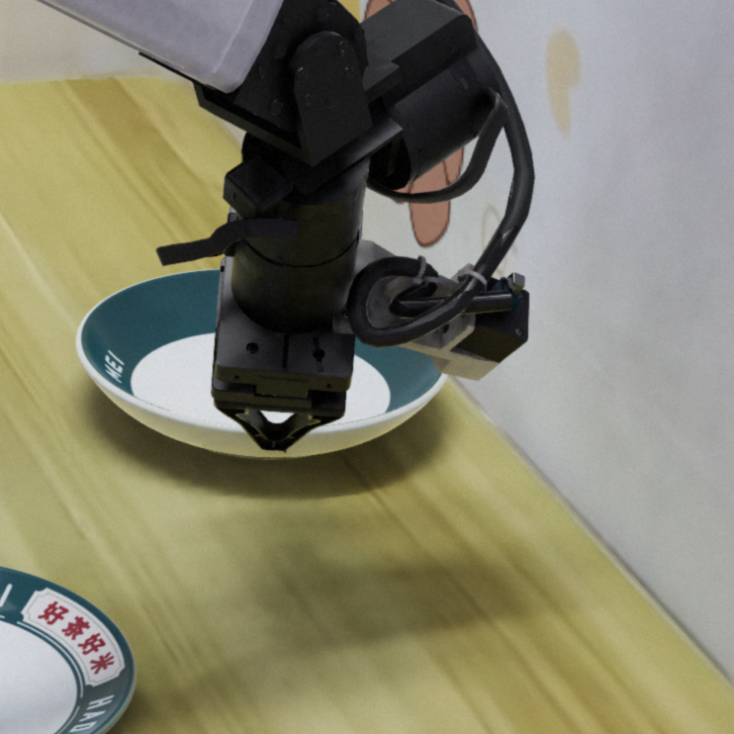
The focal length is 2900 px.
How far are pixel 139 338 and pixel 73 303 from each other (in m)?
0.102

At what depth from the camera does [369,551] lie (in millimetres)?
1487

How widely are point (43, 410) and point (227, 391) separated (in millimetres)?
268

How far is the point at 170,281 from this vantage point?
1.669 m

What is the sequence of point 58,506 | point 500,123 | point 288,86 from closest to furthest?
point 288,86
point 500,123
point 58,506

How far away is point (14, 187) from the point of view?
188.0cm

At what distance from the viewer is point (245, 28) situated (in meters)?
1.197

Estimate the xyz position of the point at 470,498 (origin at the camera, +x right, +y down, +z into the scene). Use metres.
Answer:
(0.055, 0.070, 1.547)

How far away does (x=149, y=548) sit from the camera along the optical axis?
1472 mm

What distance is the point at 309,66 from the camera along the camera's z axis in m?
1.222

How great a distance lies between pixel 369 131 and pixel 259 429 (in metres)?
0.192

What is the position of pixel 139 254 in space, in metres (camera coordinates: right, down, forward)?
(-0.141, -0.070, 1.800)

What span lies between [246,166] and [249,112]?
2.5 centimetres

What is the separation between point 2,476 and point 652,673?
0.366m

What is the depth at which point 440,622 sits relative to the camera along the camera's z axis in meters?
1.429

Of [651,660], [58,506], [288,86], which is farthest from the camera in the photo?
[58,506]

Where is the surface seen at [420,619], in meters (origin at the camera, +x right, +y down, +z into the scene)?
(0.027, 0.125, 1.430)

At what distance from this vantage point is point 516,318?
137.9cm

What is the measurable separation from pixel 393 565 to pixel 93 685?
212mm

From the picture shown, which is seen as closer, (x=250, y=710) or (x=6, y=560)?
(x=250, y=710)

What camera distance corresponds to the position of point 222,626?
140.9 cm

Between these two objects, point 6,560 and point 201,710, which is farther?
point 6,560
